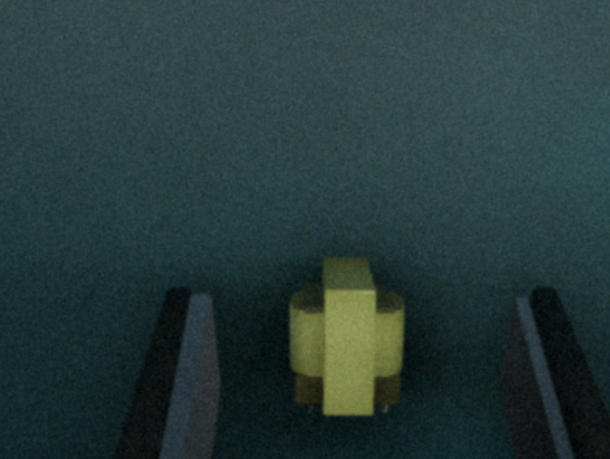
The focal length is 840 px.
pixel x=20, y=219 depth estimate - 0.153 meters
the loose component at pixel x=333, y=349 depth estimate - 0.130 meters
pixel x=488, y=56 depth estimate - 0.147 meters
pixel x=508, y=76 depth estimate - 0.148 meters
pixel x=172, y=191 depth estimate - 0.152 meters
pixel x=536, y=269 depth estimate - 0.154 meters
